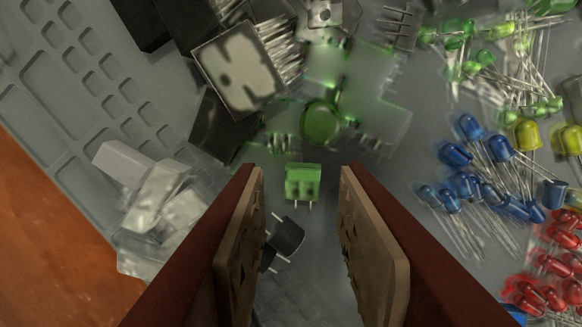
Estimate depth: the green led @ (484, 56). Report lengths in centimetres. 7.1 cm
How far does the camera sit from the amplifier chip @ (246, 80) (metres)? 0.076 m
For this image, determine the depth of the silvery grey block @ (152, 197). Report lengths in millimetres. 90 mm
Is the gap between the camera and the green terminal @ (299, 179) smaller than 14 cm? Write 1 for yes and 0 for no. 1
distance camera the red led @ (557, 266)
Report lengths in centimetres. 8.3 cm
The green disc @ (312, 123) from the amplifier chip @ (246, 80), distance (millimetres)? 25 mm
